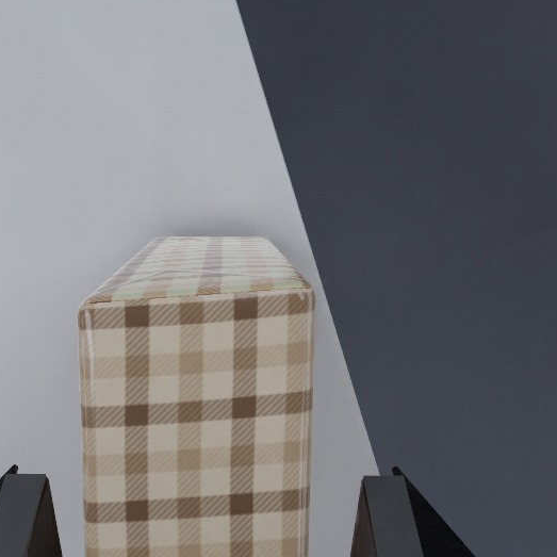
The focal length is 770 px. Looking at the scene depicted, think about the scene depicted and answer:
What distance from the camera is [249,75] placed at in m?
0.195

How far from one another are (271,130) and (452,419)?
0.910m

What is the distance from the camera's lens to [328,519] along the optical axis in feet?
0.691

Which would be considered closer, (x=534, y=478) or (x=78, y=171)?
(x=78, y=171)

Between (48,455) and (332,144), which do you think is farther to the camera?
(332,144)

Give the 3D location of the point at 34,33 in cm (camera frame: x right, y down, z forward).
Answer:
(-6.1, -6.2, 19.0)

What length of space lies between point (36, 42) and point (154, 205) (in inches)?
1.98

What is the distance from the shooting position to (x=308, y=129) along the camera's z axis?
0.984 meters

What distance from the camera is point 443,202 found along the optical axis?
3.305ft

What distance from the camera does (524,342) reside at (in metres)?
1.039

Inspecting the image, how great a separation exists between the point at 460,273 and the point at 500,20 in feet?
1.051

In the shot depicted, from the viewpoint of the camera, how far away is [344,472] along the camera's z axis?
0.209m

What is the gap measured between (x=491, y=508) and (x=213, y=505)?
1.049 metres

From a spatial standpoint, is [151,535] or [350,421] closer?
[151,535]

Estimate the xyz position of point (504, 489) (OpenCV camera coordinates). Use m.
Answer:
(0.307, 0.287, 1.065)

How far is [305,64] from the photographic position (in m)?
0.973

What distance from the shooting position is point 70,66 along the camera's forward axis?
0.630 feet

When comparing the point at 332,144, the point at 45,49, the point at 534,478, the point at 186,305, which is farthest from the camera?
the point at 534,478

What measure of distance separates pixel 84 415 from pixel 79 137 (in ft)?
0.365

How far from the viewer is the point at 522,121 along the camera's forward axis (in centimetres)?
100.0

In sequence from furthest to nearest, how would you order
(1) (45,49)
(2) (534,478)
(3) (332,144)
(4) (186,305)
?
(2) (534,478) > (3) (332,144) > (1) (45,49) > (4) (186,305)

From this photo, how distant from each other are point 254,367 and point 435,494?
1.022 meters

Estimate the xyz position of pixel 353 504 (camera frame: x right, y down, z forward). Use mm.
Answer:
(20, 62, 210)
